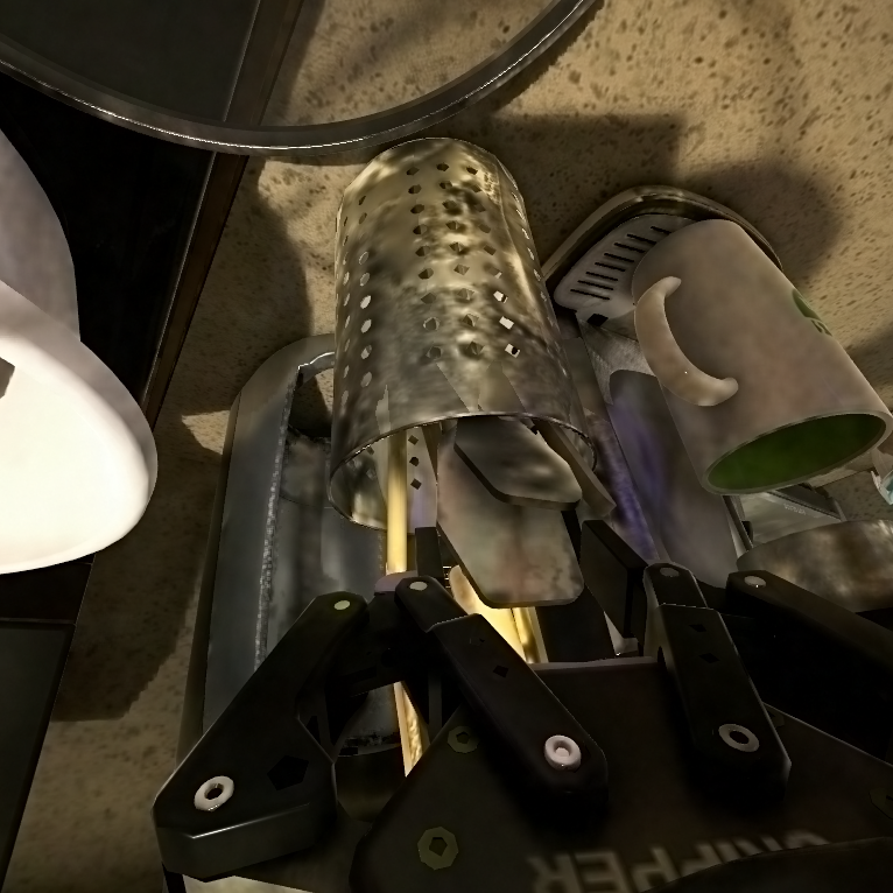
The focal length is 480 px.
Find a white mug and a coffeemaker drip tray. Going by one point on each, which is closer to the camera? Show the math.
White mug: pixel (742, 338), depth ~ 24.2 cm
Coffeemaker drip tray: pixel (582, 286), depth ~ 32.9 cm
Compare the depths: 24.2 < 32.9
Closer to the camera: white mug
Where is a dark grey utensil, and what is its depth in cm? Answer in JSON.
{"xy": [512, 466], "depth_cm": 14.3}
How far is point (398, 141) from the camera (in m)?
0.260
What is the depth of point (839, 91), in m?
0.256
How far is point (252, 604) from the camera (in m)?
0.292
